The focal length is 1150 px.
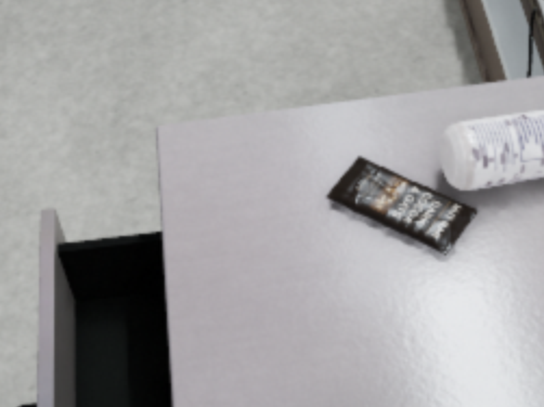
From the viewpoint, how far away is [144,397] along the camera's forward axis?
130.2cm

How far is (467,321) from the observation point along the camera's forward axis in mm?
1066

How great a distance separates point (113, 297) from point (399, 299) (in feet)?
1.432

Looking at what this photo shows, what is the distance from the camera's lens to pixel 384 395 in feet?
3.358

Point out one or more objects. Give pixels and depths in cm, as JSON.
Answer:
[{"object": "white plastic bottle", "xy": [519, 141], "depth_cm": 111.0}, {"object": "black snack bar", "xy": [438, 230], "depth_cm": 111.2}]

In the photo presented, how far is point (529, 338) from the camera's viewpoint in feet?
3.449

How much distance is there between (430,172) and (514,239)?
11.2 centimetres

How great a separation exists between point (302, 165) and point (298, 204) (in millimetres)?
51

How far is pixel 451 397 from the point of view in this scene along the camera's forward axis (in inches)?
40.12

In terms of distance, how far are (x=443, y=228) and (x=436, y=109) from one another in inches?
6.53

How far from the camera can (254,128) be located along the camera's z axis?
48.25 inches

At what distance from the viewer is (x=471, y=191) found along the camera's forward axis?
1157 mm

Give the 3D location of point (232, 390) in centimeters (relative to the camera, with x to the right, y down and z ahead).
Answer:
(-3.5, 16.9, 103.3)

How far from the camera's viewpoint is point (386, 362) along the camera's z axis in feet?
3.423

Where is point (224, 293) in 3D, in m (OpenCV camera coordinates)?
(-0.046, 0.086, 1.099)
